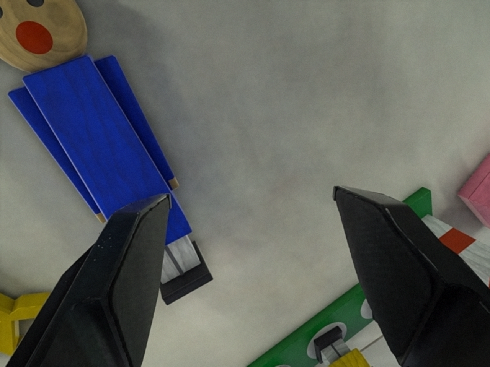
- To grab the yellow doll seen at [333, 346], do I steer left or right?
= right
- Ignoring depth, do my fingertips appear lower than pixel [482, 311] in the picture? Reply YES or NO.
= NO
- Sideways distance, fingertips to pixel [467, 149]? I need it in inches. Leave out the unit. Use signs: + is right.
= +7.6
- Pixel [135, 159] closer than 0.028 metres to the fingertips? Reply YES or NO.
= NO
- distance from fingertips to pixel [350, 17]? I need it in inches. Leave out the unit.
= 4.8
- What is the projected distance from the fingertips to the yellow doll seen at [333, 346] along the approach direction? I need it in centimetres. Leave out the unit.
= 5.5
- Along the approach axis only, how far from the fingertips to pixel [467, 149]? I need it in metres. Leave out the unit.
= 0.135
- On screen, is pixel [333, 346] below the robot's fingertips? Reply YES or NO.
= YES
